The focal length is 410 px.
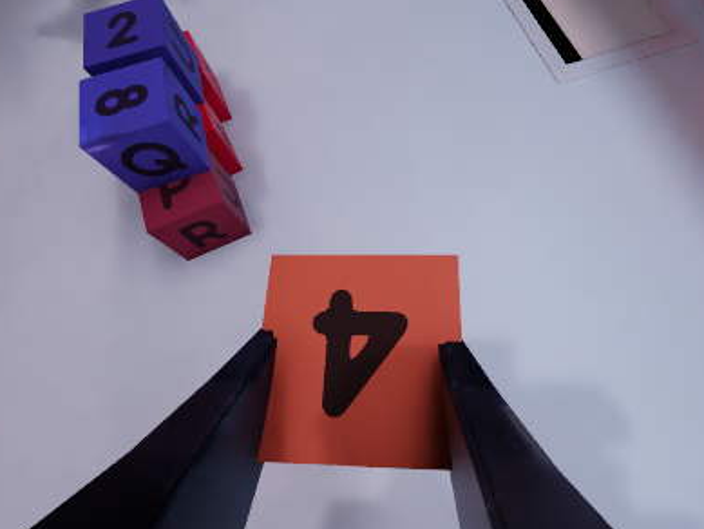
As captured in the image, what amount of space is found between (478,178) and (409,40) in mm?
151

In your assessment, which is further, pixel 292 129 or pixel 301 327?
pixel 292 129

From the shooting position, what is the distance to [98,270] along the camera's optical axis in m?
0.31

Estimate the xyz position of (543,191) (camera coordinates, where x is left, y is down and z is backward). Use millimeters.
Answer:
(-137, -53, -280)

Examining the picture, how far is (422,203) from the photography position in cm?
29.1

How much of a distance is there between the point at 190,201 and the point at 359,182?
0.12m

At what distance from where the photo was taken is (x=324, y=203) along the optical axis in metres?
0.30

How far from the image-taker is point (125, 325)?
0.29 metres

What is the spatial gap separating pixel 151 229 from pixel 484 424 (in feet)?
0.79

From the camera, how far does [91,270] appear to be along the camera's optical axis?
0.31m

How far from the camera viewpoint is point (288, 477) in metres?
0.24

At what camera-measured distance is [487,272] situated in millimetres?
266

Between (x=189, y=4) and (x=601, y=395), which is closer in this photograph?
(x=601, y=395)

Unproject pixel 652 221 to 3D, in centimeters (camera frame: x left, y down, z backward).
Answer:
(-20.2, -2.9, -26.0)

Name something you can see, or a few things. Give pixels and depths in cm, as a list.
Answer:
- orange block [359,403]: 9.5 cm
- red block [212,203]: 25.9 cm
- purple block [123,105]: 23.1 cm

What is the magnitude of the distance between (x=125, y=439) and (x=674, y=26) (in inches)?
19.94

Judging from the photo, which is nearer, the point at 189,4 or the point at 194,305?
the point at 194,305

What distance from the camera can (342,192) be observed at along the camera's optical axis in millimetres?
305
